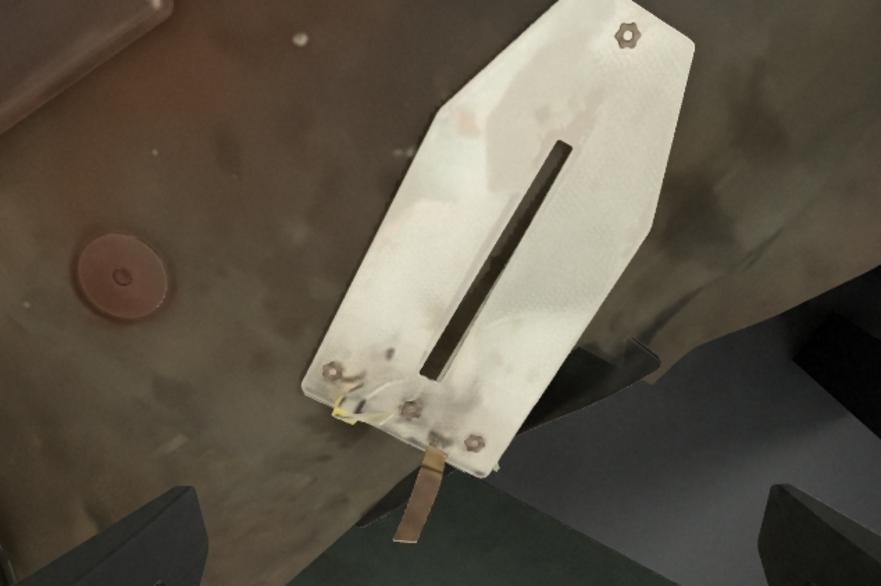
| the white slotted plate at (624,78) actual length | 15.7cm |
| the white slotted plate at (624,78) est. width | 7.9cm |
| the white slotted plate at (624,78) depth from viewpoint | 20.7cm |
